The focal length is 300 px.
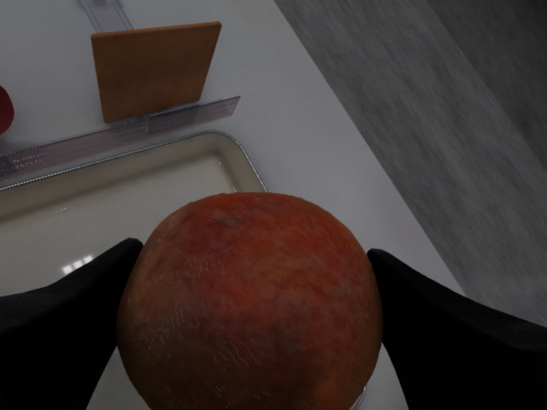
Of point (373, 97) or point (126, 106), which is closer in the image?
point (126, 106)

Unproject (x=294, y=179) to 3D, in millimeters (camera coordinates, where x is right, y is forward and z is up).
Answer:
(22, 306, 26)

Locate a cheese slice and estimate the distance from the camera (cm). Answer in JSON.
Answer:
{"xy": [141, 61], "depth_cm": 20.0}

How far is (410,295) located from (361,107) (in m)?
1.659

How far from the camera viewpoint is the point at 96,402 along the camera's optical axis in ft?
0.598

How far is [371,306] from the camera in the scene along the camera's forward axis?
0.329ft

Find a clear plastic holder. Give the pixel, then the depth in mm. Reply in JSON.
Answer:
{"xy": [43, 155], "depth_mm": 199}

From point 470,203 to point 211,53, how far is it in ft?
6.229

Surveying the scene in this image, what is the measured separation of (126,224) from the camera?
0.224 m

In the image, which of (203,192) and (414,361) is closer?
(414,361)

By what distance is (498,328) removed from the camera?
67 millimetres

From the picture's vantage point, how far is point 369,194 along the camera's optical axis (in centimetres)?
34.4

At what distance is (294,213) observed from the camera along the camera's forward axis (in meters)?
0.111

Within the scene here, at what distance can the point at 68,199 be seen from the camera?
212 millimetres

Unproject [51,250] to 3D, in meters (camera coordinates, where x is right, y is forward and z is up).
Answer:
(-0.149, 0.199, -0.031)

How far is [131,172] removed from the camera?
0.756ft

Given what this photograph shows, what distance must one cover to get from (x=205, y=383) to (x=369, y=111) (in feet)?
5.645

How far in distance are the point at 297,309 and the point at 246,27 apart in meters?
0.361

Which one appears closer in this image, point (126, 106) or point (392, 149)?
point (126, 106)
